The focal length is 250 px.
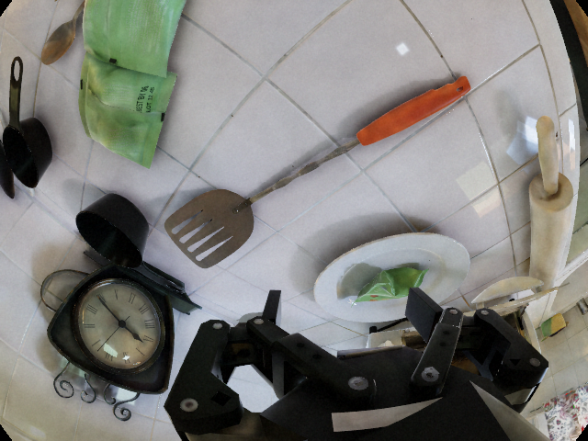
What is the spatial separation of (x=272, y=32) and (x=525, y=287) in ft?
1.37

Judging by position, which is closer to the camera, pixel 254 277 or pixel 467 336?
pixel 467 336

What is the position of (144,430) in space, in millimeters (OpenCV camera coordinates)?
(-219, 308, 219)

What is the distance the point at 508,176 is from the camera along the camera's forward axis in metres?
0.19

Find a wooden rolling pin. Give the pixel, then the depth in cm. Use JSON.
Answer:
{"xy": [548, 194], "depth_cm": 15.8}

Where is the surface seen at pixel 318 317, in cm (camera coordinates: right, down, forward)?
(4.3, 17.1, 41.2)

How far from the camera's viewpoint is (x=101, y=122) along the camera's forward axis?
15.7 centimetres

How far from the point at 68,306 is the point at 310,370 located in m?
0.34

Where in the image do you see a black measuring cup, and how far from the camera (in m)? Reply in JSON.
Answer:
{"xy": [103, 224], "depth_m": 0.258}

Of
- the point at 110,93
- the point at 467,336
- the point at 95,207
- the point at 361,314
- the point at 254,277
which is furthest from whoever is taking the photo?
the point at 361,314

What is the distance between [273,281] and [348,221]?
0.15m

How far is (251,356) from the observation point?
0.332 ft

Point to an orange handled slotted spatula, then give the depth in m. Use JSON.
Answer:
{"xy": [419, 107], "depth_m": 0.148}

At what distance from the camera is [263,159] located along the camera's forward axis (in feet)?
0.67

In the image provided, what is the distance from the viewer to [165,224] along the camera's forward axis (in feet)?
0.76

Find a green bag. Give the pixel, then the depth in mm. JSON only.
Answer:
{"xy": [111, 95], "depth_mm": 135}

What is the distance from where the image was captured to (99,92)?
0.13m

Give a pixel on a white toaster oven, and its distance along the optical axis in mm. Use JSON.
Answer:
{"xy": [518, 322], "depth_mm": 327}

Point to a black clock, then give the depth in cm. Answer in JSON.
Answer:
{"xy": [104, 307], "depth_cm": 24.5}

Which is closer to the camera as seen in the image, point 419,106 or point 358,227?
point 419,106

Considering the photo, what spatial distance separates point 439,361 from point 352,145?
0.16 m

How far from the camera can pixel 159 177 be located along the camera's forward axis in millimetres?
221

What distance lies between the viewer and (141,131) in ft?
0.57
